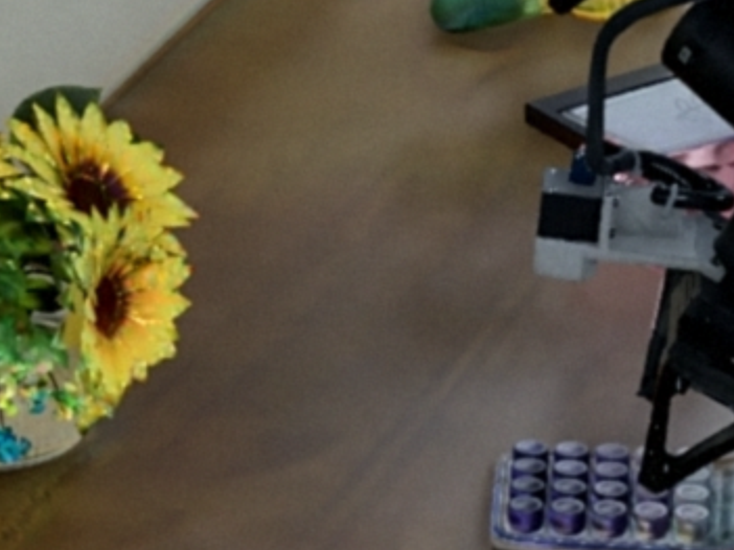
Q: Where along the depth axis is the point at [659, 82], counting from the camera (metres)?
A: 4.34 m
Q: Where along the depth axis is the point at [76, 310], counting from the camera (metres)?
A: 3.84 m
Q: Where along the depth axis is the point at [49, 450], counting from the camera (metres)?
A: 3.92 m
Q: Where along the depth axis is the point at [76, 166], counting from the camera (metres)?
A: 3.90 m
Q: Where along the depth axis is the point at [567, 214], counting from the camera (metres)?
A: 3.80 m
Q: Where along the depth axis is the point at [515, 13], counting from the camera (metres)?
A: 4.41 m
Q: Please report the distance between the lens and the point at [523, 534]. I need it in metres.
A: 3.83 m
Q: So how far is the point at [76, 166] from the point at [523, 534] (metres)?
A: 0.29 m
